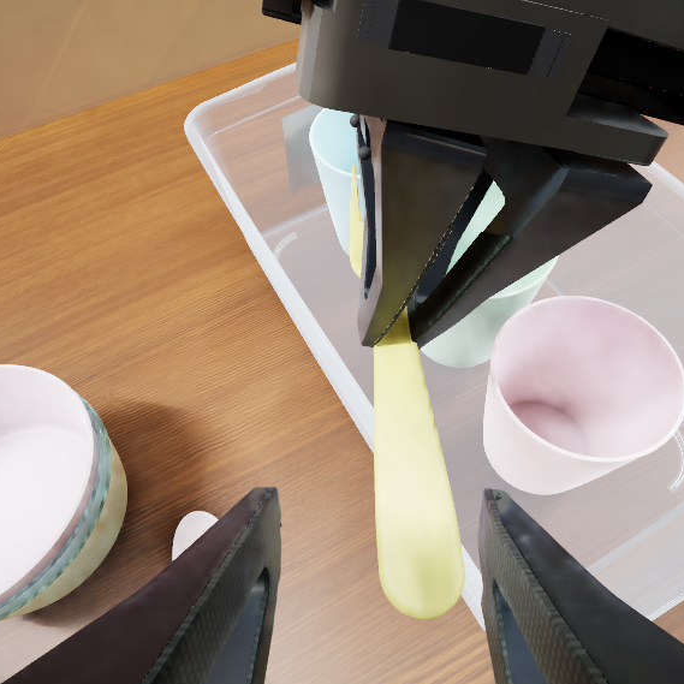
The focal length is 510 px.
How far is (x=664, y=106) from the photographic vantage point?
0.120 meters

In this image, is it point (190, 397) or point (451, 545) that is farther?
point (190, 397)

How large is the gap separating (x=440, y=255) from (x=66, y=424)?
0.229m

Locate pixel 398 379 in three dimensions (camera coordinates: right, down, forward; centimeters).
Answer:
(1.7, 1.1, 15.1)

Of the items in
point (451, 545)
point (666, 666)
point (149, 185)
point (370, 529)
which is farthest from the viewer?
point (149, 185)

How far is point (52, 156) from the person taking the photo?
44.3 centimetres

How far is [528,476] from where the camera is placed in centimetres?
22.6

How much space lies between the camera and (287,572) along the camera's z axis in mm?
251

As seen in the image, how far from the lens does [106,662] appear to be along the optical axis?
0.047 metres

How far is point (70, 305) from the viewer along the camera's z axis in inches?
14.01

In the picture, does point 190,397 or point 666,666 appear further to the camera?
point 190,397

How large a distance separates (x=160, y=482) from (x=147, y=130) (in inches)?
12.44

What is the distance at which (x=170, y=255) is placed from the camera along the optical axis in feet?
1.227

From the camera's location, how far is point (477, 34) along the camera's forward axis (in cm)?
8.2

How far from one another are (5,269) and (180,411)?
0.187 meters

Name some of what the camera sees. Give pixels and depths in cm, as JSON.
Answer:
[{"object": "yellow fork", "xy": [404, 540], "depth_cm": 12.7}, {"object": "pink cup", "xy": [610, 408], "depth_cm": 24.4}, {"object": "green bowl", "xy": [82, 570], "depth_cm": 23.6}]

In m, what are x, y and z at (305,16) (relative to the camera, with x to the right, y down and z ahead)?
(-0.006, -0.053, 0.087)

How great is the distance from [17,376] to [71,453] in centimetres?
4.8
